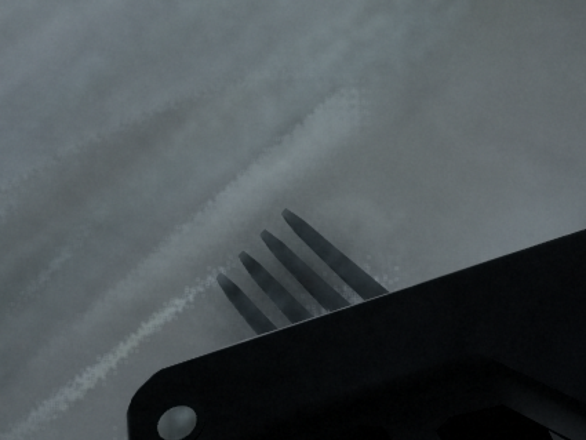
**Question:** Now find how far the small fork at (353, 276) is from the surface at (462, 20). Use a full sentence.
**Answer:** The estimated distance from the small fork at (353, 276) to the surface at (462, 20) is 0.079 metres.

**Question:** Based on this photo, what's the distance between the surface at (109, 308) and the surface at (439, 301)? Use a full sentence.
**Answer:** A straight line from the surface at (109, 308) to the surface at (439, 301) would be 0.135 metres long.

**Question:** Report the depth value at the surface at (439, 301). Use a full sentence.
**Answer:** The surface at (439, 301) lies at roughly 0.164 metres from the camera.

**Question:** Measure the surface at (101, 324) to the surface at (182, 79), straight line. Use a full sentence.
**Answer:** The distance from the surface at (101, 324) to the surface at (182, 79) is 0.051 metres.

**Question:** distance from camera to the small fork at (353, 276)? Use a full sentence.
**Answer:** The distance between the lens and the small fork at (353, 276) is 0.288 metres.

